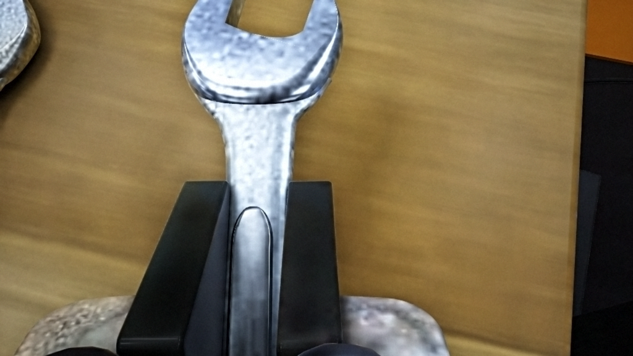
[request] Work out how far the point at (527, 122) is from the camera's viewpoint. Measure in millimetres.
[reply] Around 135 mm.
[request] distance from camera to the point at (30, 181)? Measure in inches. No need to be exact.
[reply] 5 in, roughly.
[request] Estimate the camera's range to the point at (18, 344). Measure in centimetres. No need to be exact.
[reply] I'd estimate 11 cm.
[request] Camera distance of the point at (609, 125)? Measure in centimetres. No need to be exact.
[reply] Roughly 97 cm.
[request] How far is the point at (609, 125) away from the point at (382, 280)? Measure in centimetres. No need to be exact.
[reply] My estimate is 100 cm.
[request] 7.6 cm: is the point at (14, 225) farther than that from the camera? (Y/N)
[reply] Y
